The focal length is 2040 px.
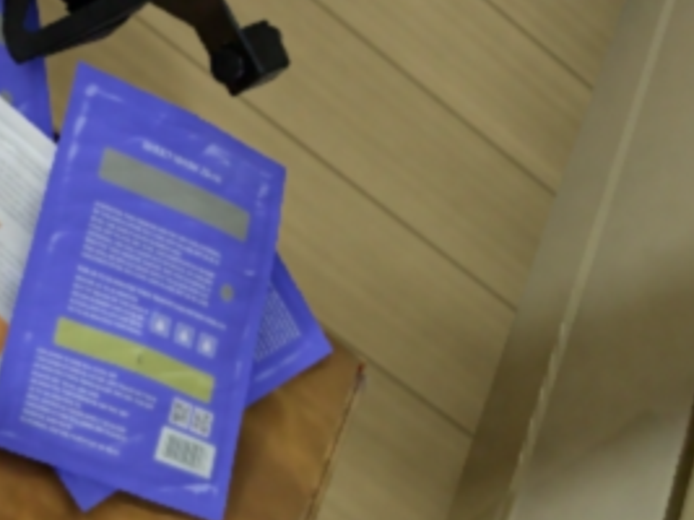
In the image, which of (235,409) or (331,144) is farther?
(331,144)

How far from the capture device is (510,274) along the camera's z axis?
7.083ft

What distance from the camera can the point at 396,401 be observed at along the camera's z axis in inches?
78.81

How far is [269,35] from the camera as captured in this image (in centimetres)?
96.8

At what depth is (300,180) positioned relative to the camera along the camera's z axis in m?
2.03

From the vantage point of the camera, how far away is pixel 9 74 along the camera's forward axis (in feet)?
2.88

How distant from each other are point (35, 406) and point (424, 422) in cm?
121.4

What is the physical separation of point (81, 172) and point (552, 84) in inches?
59.03

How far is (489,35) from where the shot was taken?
2.27 m

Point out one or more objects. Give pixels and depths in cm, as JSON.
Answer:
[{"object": "purple packet", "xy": [185, 196], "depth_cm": 88.2}]

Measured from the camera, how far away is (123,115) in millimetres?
872

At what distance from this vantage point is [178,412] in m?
0.86

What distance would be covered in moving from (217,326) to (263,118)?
1.16 metres

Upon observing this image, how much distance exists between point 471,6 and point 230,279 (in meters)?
1.42

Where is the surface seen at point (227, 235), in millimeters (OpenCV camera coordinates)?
(-52, -11, 894)

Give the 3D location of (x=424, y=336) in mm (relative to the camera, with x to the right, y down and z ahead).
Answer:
(79, 77, 2055)
